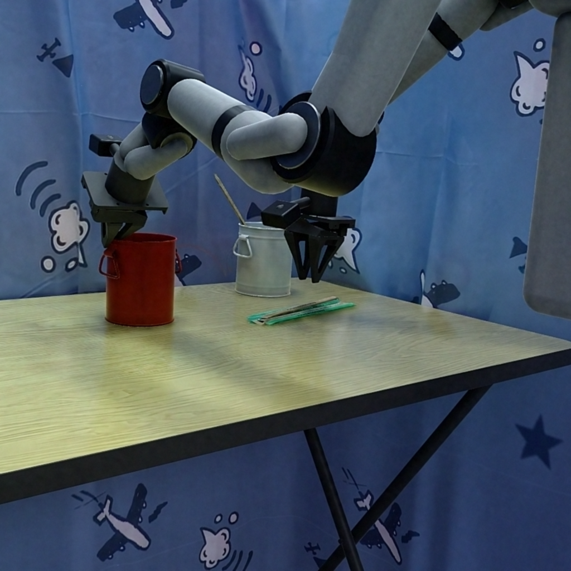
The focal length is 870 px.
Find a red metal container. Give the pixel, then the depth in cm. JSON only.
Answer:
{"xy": [138, 260], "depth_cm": 115.5}

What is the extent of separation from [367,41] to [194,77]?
31.5cm

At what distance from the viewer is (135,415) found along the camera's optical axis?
81.8 cm

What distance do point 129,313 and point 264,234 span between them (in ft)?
1.105

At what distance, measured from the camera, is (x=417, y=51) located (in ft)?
3.835

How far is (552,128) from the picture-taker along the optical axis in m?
0.802

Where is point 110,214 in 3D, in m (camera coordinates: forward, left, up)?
(1.097, 0.221, 0.089)

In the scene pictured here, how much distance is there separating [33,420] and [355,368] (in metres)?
0.404

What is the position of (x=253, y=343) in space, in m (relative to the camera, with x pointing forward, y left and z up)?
(1.131, 0.042, -0.075)

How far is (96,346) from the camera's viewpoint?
105.7 cm

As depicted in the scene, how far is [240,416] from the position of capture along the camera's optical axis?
0.837 m

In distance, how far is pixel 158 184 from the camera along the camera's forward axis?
1153 millimetres

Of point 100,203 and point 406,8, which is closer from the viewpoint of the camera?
point 406,8

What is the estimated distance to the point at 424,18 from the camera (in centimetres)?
75.9

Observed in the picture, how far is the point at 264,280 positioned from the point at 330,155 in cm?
68.0

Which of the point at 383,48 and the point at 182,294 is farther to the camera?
the point at 182,294

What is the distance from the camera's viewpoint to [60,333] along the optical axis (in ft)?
3.643

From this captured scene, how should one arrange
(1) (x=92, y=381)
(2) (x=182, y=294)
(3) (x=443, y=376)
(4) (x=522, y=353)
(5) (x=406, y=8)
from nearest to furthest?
(5) (x=406, y=8)
(1) (x=92, y=381)
(3) (x=443, y=376)
(4) (x=522, y=353)
(2) (x=182, y=294)
